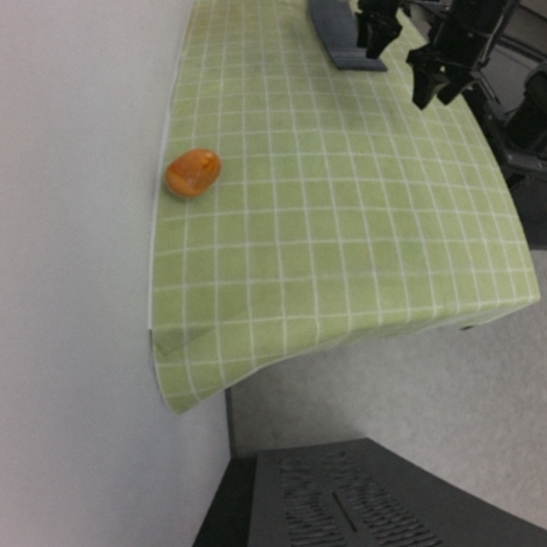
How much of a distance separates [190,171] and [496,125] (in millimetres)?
579

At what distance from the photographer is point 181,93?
1.574 ft

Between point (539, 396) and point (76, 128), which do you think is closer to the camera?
point (76, 128)

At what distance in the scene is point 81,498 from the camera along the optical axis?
0.15 metres

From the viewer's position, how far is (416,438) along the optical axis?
38.69 inches

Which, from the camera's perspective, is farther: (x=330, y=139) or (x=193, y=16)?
(x=193, y=16)

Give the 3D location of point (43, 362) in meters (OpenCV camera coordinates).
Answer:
(-0.144, 0.054, 0.155)

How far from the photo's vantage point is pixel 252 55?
519mm

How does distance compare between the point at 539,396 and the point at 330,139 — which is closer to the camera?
the point at 330,139

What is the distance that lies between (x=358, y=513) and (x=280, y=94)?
74.8cm

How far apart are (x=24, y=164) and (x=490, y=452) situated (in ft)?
5.13

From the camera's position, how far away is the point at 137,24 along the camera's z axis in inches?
11.73

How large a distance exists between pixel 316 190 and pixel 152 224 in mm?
227

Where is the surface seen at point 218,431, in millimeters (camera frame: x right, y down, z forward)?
(-146, 417, 756)

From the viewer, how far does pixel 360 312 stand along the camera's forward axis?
1.207 ft

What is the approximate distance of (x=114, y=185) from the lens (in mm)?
284

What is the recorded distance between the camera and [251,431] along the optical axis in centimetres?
99.2

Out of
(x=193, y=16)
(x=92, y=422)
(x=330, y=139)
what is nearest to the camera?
(x=92, y=422)

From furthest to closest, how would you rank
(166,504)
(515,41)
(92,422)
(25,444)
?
(515,41), (166,504), (92,422), (25,444)

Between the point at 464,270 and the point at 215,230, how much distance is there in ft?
1.14

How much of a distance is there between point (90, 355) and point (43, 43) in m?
0.24

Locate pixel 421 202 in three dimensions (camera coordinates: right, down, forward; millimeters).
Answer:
(216, -106, 420)

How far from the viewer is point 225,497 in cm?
55.8
